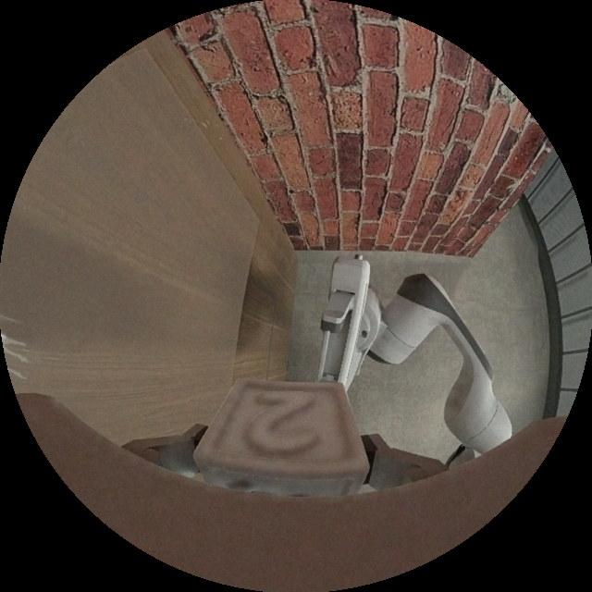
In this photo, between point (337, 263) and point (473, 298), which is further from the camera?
point (473, 298)

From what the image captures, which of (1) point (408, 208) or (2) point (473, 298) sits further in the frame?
(2) point (473, 298)

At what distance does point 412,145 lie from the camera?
314 millimetres

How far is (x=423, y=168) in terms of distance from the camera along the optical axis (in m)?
0.369

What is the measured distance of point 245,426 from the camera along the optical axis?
2.37 inches

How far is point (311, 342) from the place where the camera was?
0.841 meters

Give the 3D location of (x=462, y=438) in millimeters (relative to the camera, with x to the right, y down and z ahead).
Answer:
(306, 262, 220)

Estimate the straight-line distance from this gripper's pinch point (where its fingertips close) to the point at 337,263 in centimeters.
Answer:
17.2

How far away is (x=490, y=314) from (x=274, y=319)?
3.250 ft

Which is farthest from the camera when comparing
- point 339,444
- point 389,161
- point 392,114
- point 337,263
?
point 389,161

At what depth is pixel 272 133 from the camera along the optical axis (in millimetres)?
340

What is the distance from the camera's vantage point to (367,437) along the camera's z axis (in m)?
0.068

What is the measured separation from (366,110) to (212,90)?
297mm

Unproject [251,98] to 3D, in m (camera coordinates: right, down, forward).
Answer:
(-0.084, -0.372, 0.252)

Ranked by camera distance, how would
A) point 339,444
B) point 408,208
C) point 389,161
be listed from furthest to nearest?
point 408,208 > point 389,161 > point 339,444

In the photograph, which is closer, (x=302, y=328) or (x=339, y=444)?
(x=339, y=444)

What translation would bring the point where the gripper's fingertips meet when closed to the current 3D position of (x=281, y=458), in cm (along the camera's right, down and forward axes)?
(0.1, -2.0, -2.7)

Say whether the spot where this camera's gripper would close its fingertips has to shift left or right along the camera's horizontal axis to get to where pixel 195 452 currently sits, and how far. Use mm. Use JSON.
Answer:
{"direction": "left", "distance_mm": 25}

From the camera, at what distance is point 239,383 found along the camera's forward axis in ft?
0.284

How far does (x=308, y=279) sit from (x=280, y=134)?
64.5 cm

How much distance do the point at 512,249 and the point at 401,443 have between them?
1.172 m

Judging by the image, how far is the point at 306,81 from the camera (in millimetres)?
216

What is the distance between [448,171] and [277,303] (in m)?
0.656

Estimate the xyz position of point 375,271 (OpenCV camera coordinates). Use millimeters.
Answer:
(350, -108, 857)

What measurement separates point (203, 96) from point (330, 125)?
0.257m

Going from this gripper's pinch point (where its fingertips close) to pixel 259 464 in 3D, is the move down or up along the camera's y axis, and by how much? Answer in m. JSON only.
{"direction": "up", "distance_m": 0.022}

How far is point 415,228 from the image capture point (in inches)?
24.55
